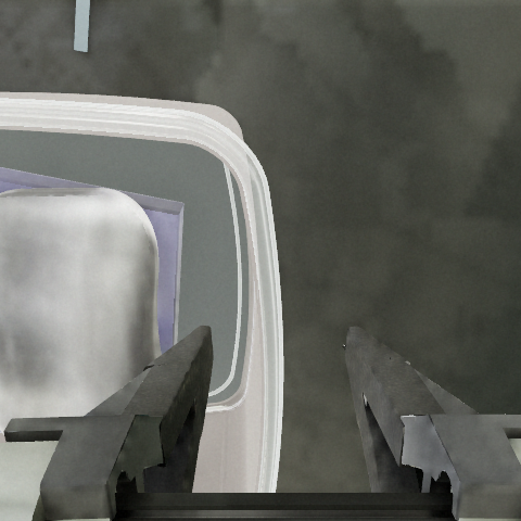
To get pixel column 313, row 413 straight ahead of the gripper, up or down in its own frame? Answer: down
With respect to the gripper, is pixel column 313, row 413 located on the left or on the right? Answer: right
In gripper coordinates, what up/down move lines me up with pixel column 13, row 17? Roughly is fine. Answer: 10 centimeters up
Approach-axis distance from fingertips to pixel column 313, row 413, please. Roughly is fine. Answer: around 7 centimeters
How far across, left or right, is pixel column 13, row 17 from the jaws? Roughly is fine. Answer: 9 centimeters to the left
